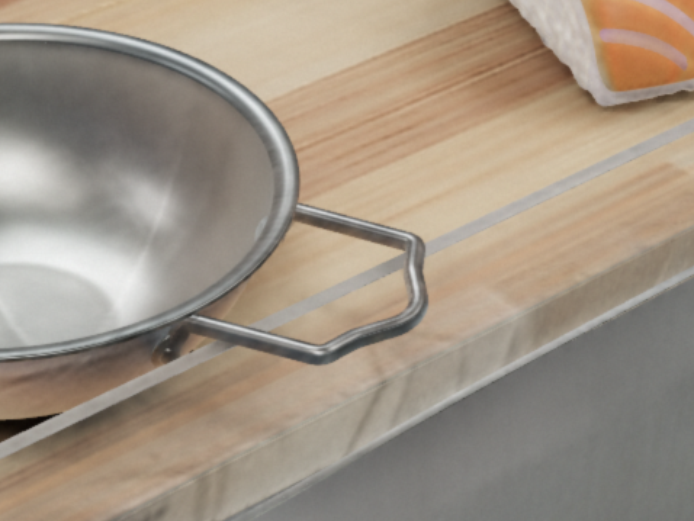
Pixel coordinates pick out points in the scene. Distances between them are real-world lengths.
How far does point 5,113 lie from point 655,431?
15.3 cm

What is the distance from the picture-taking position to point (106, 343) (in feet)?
1.340

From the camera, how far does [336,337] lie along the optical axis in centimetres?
41.3

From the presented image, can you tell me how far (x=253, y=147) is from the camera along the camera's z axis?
460 millimetres

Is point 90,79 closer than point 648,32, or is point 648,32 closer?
point 90,79

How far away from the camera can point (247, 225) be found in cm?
45.8

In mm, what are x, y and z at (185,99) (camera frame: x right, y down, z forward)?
(-27, -27, 474)

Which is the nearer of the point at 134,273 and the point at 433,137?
the point at 134,273

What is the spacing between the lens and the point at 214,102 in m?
0.469

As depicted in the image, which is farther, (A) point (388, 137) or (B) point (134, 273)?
(A) point (388, 137)

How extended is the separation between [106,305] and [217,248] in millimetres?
21

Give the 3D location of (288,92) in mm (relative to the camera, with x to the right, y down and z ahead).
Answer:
(-11, -32, 526)

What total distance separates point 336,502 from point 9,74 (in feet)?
0.311

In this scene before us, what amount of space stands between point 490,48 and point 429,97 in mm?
22

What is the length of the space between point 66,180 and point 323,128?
0.184 ft

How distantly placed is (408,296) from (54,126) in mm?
90

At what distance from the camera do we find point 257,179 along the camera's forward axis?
18.04 inches

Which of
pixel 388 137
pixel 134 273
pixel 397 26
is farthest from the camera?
pixel 397 26

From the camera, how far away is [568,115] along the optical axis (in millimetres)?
523

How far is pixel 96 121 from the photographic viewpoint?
1.584 feet

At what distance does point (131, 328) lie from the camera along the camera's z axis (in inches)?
16.19

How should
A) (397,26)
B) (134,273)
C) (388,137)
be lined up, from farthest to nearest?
1. (397,26)
2. (388,137)
3. (134,273)

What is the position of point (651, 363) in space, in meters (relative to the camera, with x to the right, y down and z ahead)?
(0.059, 0.020, 0.545)
